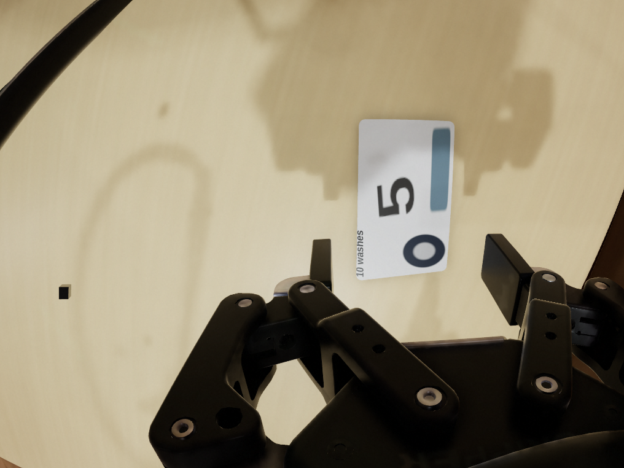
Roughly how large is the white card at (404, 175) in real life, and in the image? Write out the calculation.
Real span ≈ 8.3 cm
Edges: (403, 275), (406, 119)
Apparent span = √((406 - 403)² + (275 - 119)²) = 156 px
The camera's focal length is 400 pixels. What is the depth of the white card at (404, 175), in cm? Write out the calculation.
Depth = focal length · real span / apparent span = 400 · 8.3 / 156 = 21.3 cm
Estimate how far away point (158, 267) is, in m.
0.21
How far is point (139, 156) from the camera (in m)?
0.19
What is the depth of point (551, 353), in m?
0.08
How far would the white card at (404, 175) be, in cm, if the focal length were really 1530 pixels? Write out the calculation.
Depth = focal length · real span / apparent span = 1530 · 8.3 / 156 = 81.4 cm
